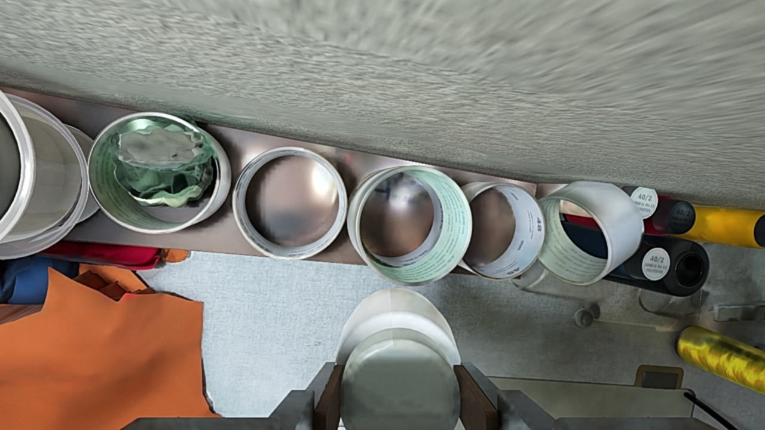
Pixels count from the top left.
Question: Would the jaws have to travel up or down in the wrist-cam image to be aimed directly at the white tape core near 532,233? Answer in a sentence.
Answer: It's up.

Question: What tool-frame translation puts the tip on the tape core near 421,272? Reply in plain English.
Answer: 22 mm to the right, 37 mm up and 137 mm forward from the fingertips.

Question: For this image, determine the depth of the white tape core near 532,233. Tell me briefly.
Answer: 348 mm.

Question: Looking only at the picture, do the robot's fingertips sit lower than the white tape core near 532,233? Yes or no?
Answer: Yes.

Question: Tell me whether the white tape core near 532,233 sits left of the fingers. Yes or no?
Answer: No

